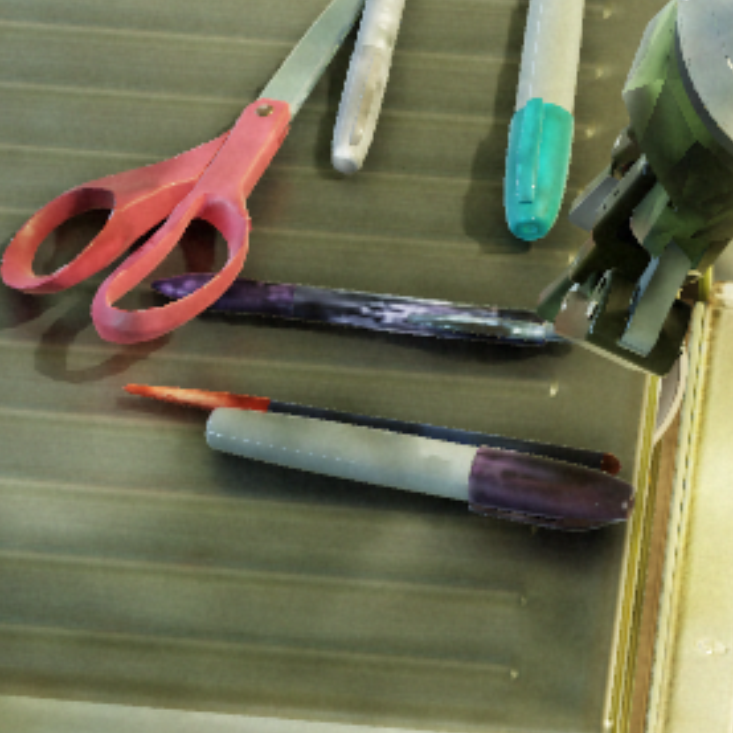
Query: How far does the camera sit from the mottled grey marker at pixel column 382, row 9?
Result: Approx. 170 cm
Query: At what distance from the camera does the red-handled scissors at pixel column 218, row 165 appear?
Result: Approx. 165 cm
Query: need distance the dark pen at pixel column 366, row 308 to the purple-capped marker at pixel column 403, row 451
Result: Approx. 7 cm
